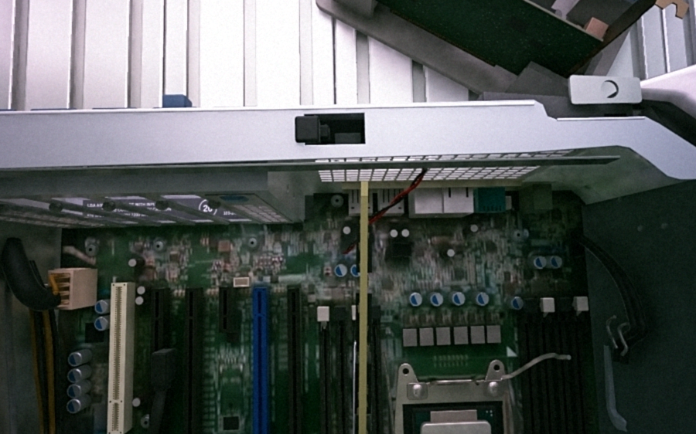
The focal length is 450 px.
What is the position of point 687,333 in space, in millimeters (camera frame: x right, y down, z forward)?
(157, 54, 205)

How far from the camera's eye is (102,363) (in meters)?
0.278

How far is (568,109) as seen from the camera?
0.512ft

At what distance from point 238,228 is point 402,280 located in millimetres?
108

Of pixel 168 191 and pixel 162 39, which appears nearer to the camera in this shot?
pixel 168 191

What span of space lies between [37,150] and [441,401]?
0.790 feet

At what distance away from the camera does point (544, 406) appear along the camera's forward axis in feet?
0.878

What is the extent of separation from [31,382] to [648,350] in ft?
1.104

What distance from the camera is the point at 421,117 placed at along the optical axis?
0.144 m

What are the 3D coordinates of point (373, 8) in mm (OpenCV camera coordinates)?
(18, -146, 319)

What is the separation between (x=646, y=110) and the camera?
163 mm

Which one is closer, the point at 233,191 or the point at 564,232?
the point at 233,191

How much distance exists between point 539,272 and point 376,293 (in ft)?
0.343

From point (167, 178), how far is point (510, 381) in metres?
0.232

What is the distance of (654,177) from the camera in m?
0.218

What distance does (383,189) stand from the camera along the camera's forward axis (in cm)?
26.9

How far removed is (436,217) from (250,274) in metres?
0.122

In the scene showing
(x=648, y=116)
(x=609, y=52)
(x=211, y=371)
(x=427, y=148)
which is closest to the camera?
(x=427, y=148)

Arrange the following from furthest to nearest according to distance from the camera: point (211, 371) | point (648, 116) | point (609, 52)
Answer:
1. point (609, 52)
2. point (211, 371)
3. point (648, 116)

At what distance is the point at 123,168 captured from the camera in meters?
0.143

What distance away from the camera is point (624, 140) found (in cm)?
14.3

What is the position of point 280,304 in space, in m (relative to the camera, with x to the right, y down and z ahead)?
(-0.042, 0.055, 0.281)

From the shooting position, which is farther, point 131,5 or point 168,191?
point 131,5
